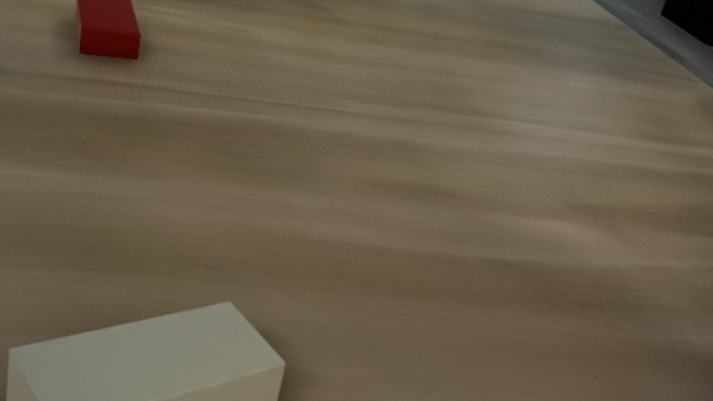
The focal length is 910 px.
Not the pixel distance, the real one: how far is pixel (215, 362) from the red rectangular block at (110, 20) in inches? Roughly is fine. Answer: 12 inches
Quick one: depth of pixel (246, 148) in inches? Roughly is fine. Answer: 16 inches
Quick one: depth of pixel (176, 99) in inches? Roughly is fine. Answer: 18 inches
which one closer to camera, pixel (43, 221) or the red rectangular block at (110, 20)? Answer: Pixel (43, 221)
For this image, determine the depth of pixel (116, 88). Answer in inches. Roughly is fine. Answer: 18 inches
